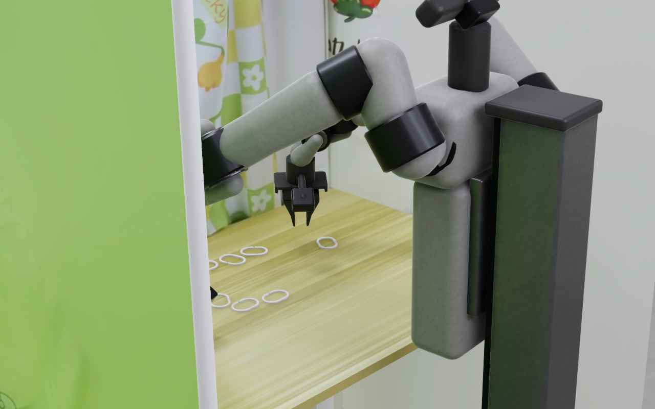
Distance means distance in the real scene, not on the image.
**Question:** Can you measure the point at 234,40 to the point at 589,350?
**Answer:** approx. 3.1 ft

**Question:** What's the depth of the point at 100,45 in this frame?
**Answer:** approx. 4.5 ft

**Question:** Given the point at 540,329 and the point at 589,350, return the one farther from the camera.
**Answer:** the point at 589,350

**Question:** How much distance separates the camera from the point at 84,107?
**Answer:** approx. 4.7 ft

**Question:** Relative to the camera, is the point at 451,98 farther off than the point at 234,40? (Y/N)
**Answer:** N

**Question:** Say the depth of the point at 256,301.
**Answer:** approx. 7.0 ft

